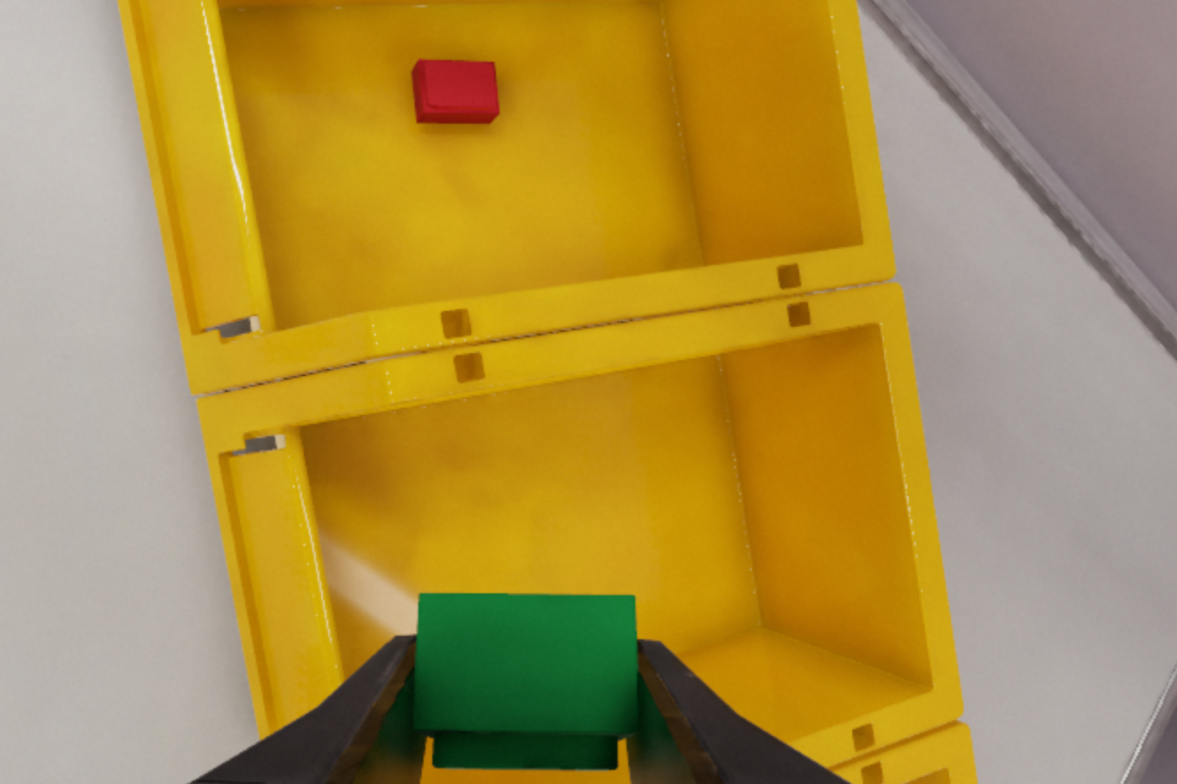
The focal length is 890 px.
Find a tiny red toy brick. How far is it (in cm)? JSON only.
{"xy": [479, 87], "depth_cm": 26.7}
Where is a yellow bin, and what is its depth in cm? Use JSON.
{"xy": [662, 55], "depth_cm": 30.2}
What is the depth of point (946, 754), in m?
0.241
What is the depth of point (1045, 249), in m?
0.363
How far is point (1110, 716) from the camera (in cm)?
37.2
